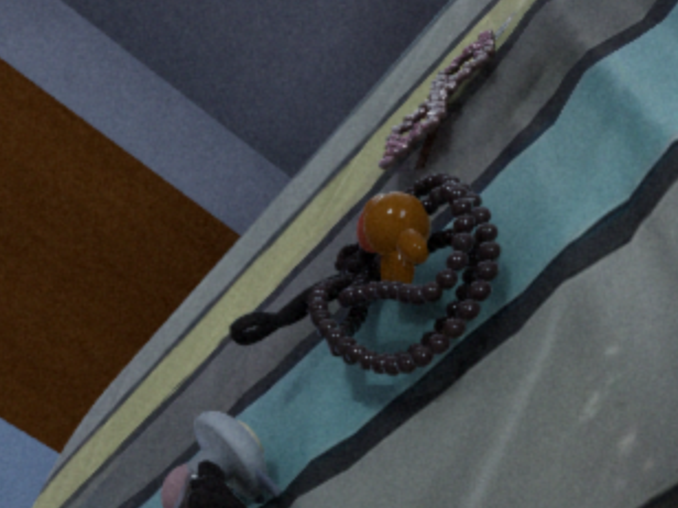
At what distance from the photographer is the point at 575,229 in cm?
13.7

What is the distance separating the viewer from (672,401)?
0.320ft

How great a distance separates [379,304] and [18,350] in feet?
5.89

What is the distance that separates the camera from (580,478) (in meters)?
0.10

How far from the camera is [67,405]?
71.46 inches

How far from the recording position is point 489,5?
0.885ft

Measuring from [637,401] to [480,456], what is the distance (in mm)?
27

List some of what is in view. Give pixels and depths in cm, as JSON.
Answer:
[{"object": "pink beaded accessory", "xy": [439, 84], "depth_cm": 22.8}, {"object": "black hair tie", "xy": [201, 502], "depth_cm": 15.6}, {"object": "dark brown bead bracelet", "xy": [379, 247], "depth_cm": 15.4}]

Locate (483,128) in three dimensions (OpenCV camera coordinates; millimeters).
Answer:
(36, -31, 203)

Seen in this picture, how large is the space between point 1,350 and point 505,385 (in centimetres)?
184.4

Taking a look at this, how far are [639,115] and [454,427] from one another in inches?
2.38

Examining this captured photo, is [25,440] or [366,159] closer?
[366,159]

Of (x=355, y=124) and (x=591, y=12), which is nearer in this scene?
(x=591, y=12)

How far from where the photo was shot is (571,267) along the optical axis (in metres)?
0.13

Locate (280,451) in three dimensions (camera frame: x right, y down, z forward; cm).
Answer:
(-1.3, 4.5, 18.0)

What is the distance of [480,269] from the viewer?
137 mm

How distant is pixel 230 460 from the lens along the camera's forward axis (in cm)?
16.7

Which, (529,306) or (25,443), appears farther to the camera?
(25,443)
